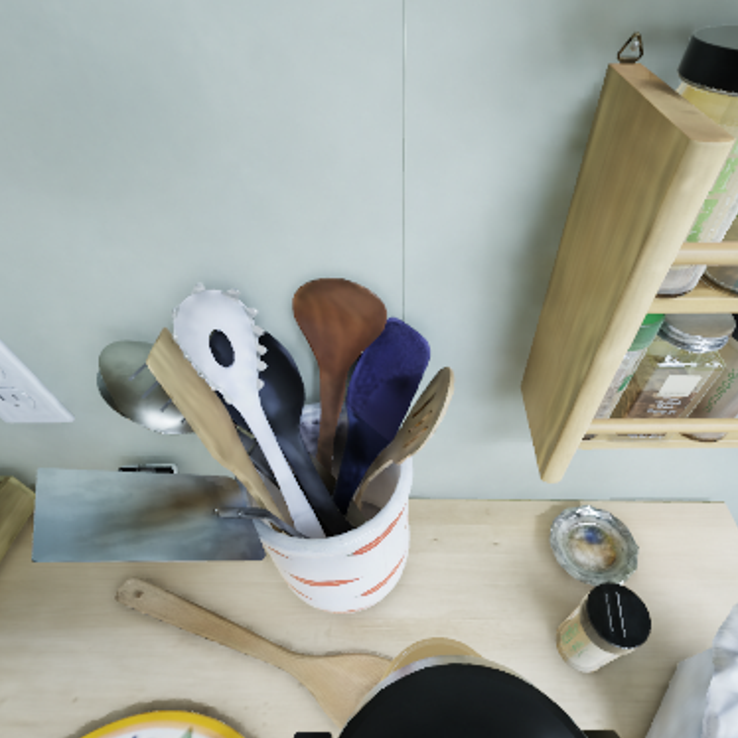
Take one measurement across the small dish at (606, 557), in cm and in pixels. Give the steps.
Real size ≈ 9.3 cm
Edge pixels: (550, 545), (636, 545)
Size in the image = 636 - 550 = 86 px
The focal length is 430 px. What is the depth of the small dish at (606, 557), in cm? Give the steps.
Distance = focal length × real size / size in the image = 430 × 9.3 / 86 = 46.5 cm
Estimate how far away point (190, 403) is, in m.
0.276
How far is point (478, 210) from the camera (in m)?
0.265
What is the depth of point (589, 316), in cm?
23.5
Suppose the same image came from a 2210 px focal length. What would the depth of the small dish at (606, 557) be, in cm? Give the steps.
Distance = focal length × real size / size in the image = 2210 × 9.3 / 86 = 239.0 cm
